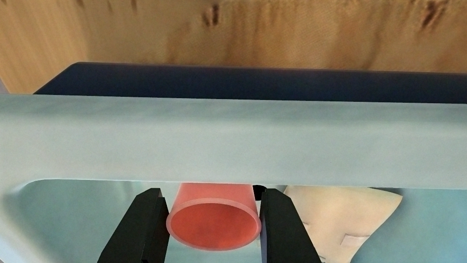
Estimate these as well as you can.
The horizontal offset in the image from the tool tip to the surface at <97, 212> is 7 centimeters left.
Among the surface at <424, 206> and the surface at <351, 229>, the end effector's fingertips are closer to the surface at <351, 229>.
Along the gripper's pointing direction, the surface at <97, 212> lies ahead of the fingertips by 1 centimeter.
